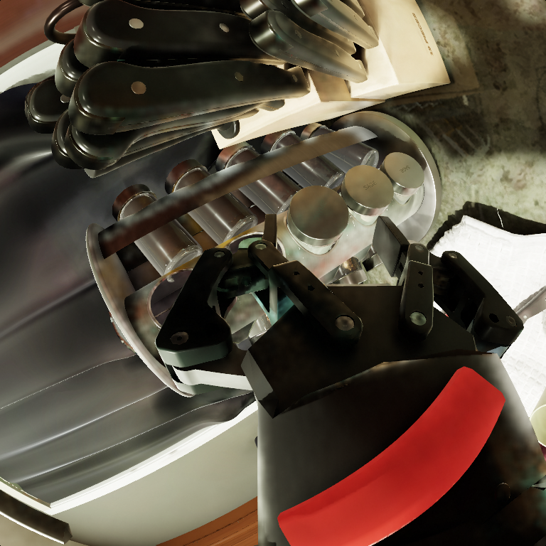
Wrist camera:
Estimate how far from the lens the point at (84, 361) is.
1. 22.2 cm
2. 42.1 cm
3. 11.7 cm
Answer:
2
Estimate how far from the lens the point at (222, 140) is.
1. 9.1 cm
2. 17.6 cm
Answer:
2
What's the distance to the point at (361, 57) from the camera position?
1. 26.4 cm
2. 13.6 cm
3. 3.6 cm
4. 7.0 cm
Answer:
2
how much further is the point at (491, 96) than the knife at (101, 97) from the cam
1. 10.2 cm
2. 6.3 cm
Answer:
1
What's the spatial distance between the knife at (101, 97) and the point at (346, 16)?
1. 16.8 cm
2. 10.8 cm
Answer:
2
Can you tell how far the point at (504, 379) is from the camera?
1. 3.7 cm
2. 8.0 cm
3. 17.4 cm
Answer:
1
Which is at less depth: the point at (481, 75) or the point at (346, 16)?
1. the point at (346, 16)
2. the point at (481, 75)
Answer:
1
